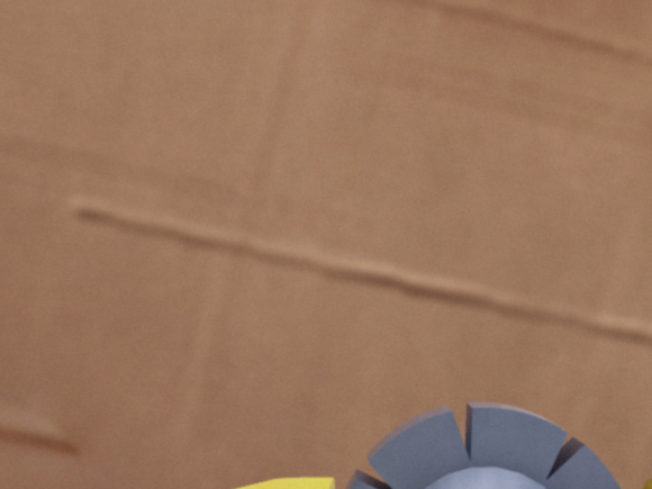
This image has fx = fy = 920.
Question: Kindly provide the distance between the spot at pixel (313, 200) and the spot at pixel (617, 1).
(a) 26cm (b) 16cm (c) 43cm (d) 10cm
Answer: (d)

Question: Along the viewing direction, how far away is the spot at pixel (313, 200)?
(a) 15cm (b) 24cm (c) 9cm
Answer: (b)

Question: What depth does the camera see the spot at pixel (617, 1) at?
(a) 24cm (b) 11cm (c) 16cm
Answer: (a)

